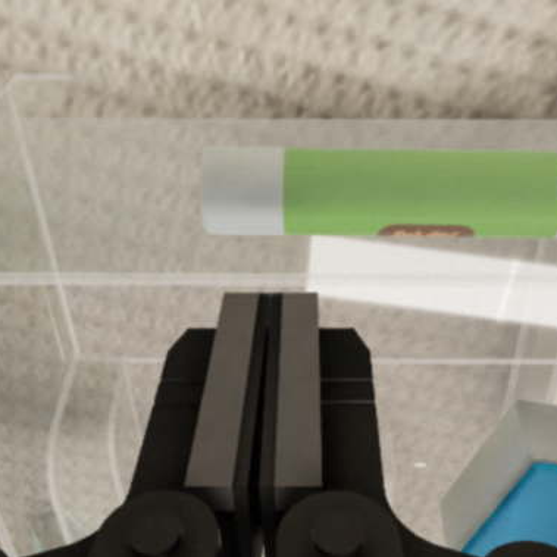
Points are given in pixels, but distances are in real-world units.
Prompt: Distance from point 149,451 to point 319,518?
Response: 2.5 cm

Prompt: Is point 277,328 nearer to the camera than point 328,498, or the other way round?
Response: point 328,498

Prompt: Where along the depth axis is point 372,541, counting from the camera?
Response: 6.9 cm

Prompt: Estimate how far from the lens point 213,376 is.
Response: 9.0 cm

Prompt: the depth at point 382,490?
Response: 8.0 cm

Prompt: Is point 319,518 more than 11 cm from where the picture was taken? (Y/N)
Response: N

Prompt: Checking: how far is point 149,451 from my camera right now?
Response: 8.6 cm

